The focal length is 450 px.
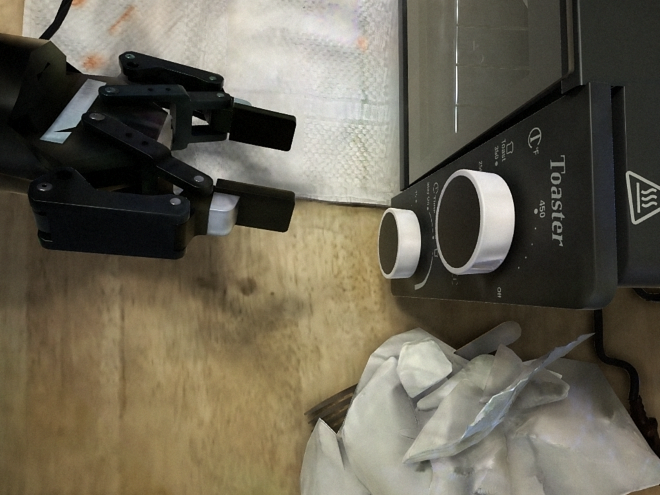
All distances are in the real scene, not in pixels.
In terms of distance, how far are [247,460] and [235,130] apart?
228mm

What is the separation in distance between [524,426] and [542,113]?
0.233 m

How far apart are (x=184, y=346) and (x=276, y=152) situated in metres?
0.157

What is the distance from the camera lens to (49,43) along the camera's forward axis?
211mm

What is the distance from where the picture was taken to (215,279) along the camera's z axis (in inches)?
12.99

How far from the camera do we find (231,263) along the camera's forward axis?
33.1cm

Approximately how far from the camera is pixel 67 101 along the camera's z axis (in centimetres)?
21.7

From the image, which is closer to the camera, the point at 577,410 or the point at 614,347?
the point at 577,410

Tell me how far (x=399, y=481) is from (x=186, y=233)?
0.659 ft

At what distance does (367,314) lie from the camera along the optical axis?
334 mm

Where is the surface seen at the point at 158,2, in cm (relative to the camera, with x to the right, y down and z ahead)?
(-13.0, -18.6, 34.0)

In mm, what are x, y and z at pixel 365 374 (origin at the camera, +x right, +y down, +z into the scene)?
(23, 83, 293)

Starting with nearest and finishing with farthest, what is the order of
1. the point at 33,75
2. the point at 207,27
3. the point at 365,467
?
the point at 33,75 < the point at 365,467 < the point at 207,27

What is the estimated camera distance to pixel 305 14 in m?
0.344

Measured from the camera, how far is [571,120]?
5.62 inches

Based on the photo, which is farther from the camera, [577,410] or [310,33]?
[310,33]

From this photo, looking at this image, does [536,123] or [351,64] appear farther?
[351,64]

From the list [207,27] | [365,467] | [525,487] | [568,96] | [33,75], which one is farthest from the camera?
[207,27]

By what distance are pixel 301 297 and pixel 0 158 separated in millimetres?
200

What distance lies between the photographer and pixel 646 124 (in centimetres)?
13.7

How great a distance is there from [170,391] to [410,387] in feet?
0.562

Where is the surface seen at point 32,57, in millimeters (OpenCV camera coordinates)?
(-128, -82, 193)

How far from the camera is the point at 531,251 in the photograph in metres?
0.161
